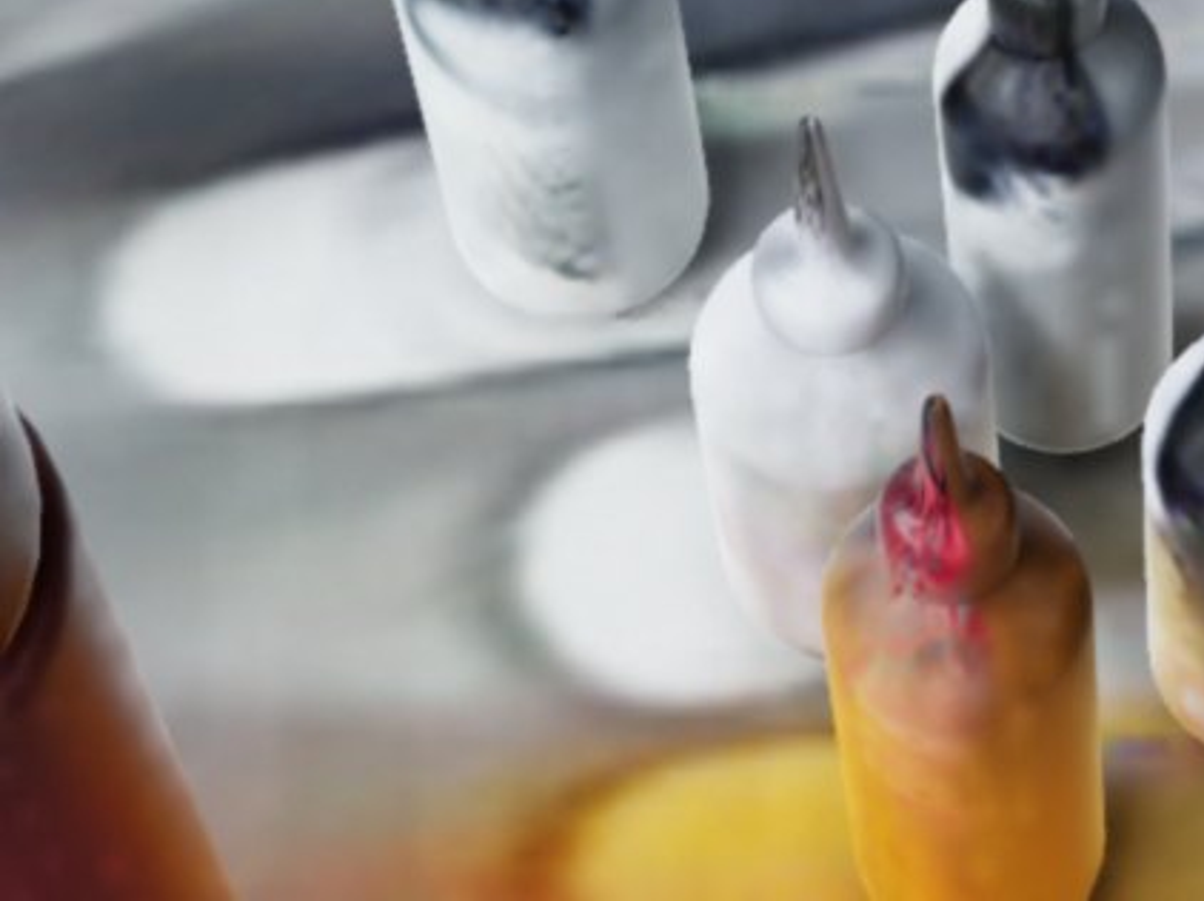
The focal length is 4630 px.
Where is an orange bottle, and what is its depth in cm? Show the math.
Position in the image: (945, 728)
Opposite edges: (824, 656), (1094, 642)
Size in pixels = sqrt((1094 - 824)^2 + (656 - 642)^2) = 270 px
True size ≈ 4.3 cm
Depth = focal length * true size / size in pixels = 4630 * 4.3 / 270 = 73.7 cm
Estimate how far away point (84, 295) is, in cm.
89.3
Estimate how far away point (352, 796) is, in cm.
83.1
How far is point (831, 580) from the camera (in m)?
0.736
